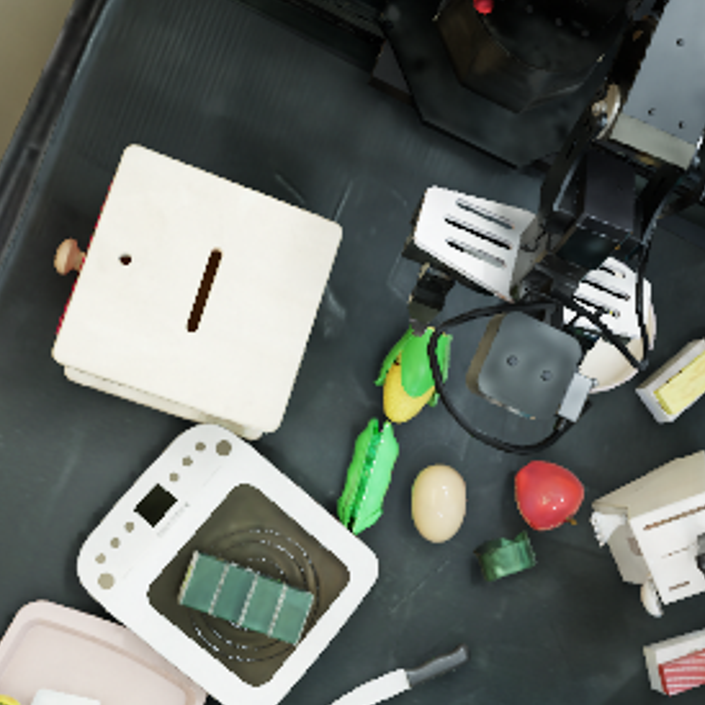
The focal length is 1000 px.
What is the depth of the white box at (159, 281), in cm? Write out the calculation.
Physical size ≈ 17.8 cm
Edge pixels: (59, 248), (309, 331)
Size in the image = √((309 − 59)² + (331 − 248)²) = 263 px
Distance from the camera = focal length × physical size / size in the image = 1000 × 17.8 / 263 = 67.7 cm
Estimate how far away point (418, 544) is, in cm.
80.4
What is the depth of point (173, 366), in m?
0.649
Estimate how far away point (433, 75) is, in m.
0.783
